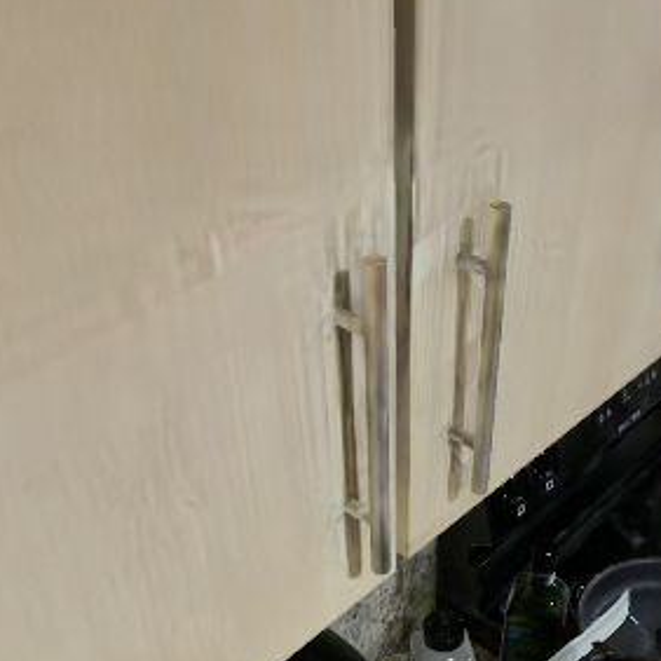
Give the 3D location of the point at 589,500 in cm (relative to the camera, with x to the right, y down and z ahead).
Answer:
(43.4, 28.3, 141.0)

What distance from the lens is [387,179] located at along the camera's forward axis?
461mm

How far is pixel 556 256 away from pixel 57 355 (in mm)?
372

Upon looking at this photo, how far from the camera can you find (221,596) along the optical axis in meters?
0.47

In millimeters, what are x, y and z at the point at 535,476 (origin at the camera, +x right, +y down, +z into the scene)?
(290, 206, 1205)

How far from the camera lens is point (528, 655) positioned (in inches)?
41.22

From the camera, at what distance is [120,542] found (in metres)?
0.41

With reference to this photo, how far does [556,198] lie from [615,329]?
0.629 ft

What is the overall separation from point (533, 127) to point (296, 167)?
0.631 feet

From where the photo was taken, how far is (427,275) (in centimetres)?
51.3

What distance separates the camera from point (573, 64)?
1.800 feet

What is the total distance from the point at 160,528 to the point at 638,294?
19.18 inches

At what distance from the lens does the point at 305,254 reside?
436mm

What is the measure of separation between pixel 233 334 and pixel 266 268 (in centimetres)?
3.4

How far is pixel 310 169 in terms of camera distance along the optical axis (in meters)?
0.42

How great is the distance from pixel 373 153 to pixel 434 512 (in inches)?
10.83

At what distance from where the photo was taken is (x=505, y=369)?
2.022 ft

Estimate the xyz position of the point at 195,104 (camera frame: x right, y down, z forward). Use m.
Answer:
(-0.049, -0.085, 0.367)
